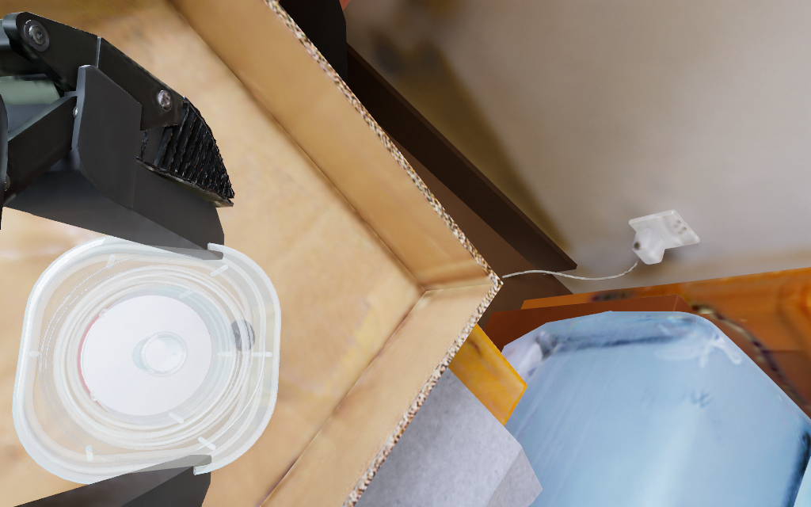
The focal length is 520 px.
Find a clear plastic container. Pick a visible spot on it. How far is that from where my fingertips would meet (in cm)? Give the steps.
Where the fingertips would meet: pixel (222, 353), depth ≈ 19.1 cm
Clear plastic container: pixel (177, 391), depth ≈ 15.8 cm
Ahead = object depth - fingertip depth = 15.8 - 19.1 = -3.3 cm
Right of the fingertips ≈ -0.2 cm
Down from the fingertips ≈ 0.5 cm
Straight-line distance = √(ahead² + right² + down²) = √((-3.3)² + (-0.2)² + 0.5²) = 3.3 cm
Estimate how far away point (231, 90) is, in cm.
26.5
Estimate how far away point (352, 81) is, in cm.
94.1
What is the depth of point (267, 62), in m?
0.246
